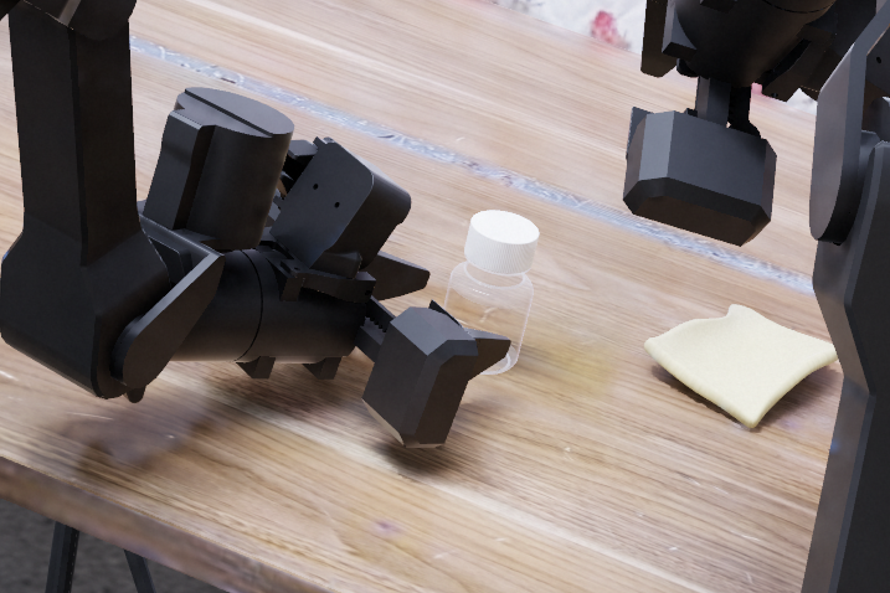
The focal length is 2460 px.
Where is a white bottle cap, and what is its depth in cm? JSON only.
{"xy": [515, 252], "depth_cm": 129.5}
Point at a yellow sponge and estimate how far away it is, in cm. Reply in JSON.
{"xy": [741, 341], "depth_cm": 140.9}
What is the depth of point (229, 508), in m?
1.16
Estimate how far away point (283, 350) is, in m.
1.22
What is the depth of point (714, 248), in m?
1.53
